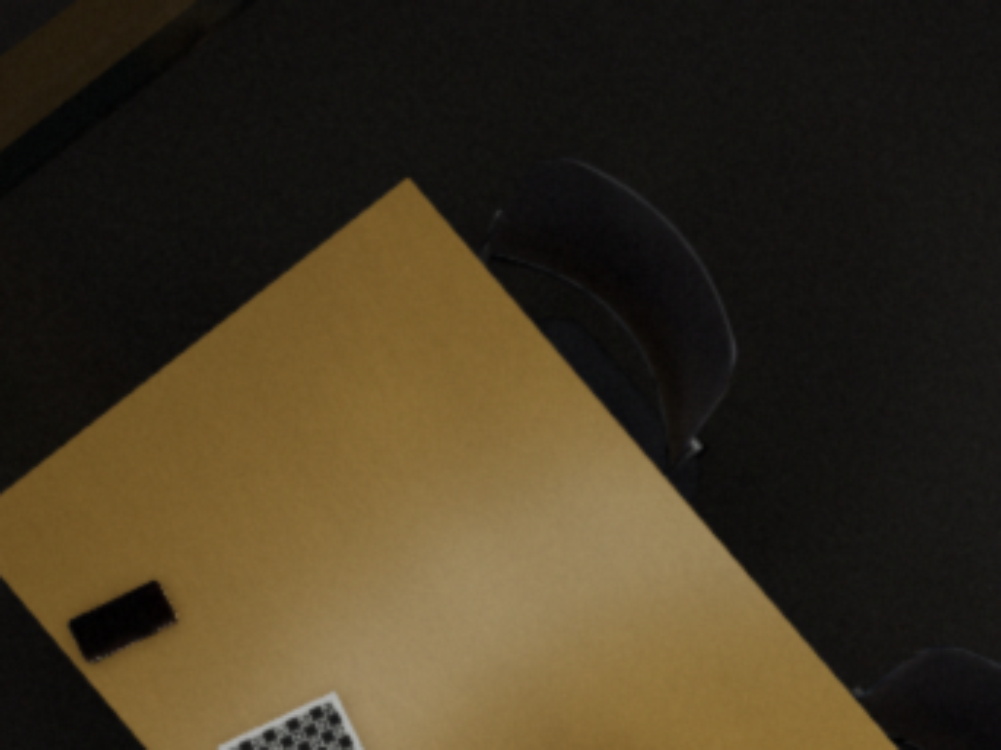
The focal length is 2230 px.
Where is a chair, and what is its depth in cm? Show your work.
Location: (681, 354)
Opposite edges: (522, 179), (715, 405)
Apparent size = √((715 - 522)² + (405 - 179)²) = 297 px
Actual size ≈ 47.6 cm
Depth = focal length × actual size / apparent size = 2230 × 47.6 / 297 = 357.4 cm
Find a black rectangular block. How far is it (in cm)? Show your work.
Location: (103, 623)
Opposite edges: (77, 644), (168, 599)
Apparent size = √((168 - 77)² + (644 - 599)²) = 102 px
Actual size ≈ 15.6 cm
Depth = focal length × actual size / apparent size = 2230 × 15.6 / 102 = 341.1 cm
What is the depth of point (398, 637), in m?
3.542
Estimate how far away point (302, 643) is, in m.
3.528
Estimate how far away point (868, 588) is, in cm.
463.9
